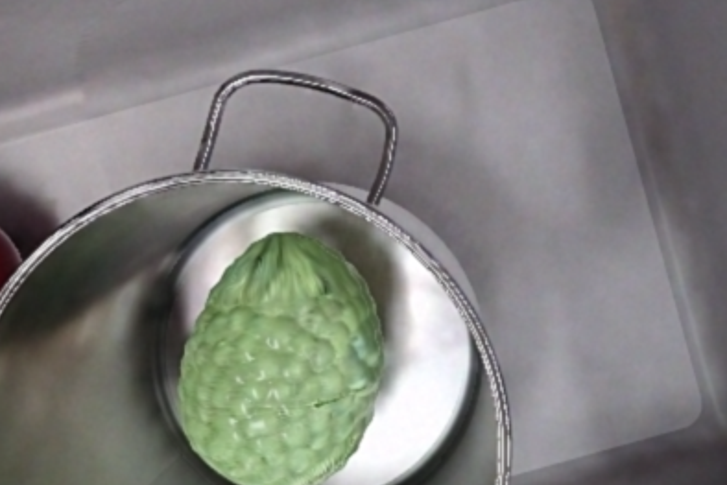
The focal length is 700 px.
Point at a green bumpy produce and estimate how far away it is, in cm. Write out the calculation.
Pixel: (272, 342)
Edges: (229, 479), (342, 254)
Size in the image = √((342 - 229)² + (479 - 254)²) = 252 px
Actual size ≈ 5.0 cm
Distance from the camera = focal length · actual size / size in the image = 700 · 5.0 / 252 = 13.9 cm
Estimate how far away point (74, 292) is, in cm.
13.6
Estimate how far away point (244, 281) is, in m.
0.141
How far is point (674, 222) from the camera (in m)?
0.178
